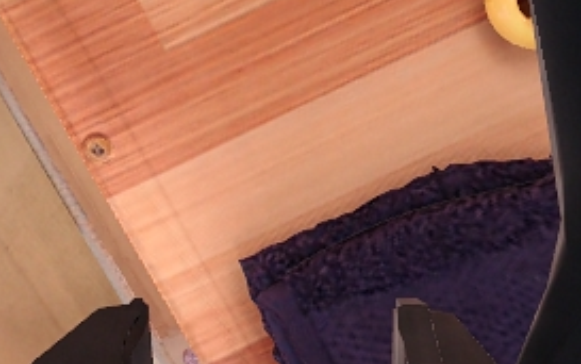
Compute the depth of point (450, 167) in camera coordinates. (in inches) about 11.1 in
Compute the depth of point (26, 290) in camera coordinates. (in inches) about 16.0 in
Compute the depth of point (86, 147) in camera coordinates. (in inches) about 11.1 in
